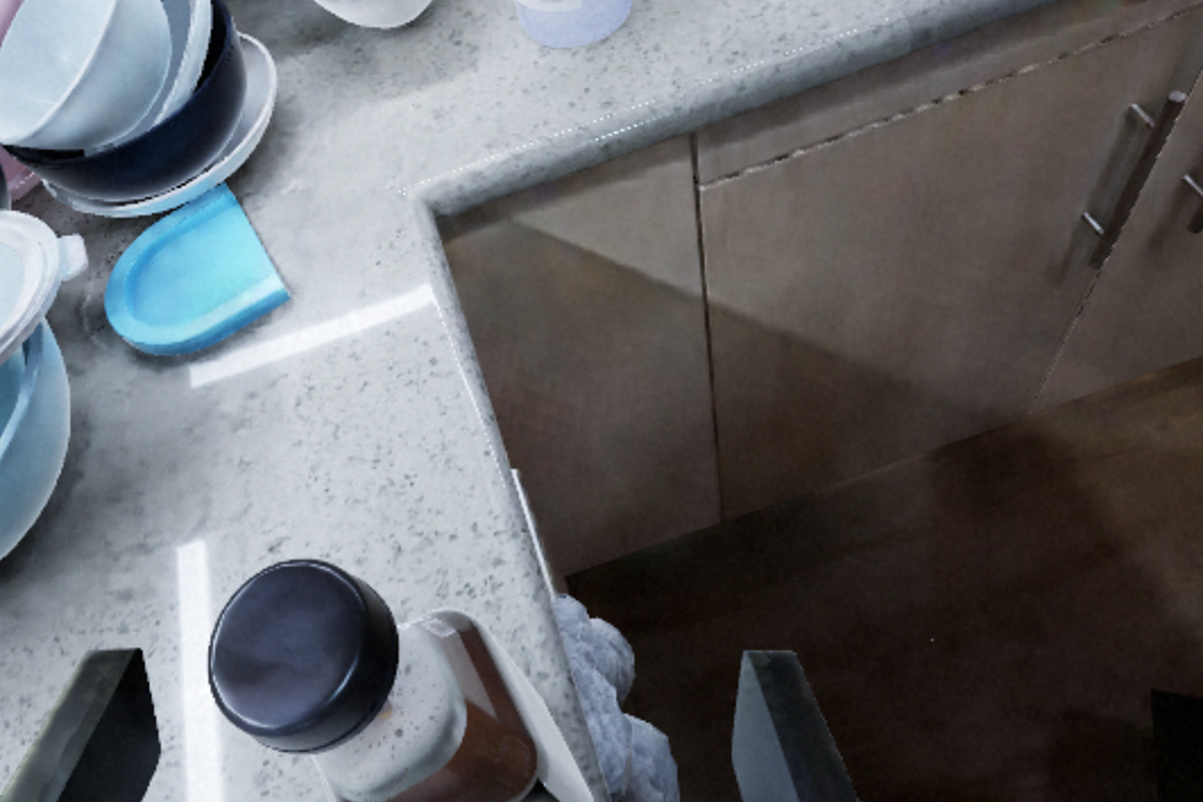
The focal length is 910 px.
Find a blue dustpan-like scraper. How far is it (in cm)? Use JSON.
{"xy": [214, 245], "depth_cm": 59.2}
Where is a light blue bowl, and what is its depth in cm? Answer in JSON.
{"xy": [84, 41], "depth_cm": 63.3}
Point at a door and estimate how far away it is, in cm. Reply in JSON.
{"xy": [950, 239], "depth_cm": 81.2}
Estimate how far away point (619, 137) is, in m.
0.576
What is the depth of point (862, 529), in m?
1.253
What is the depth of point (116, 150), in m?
0.550
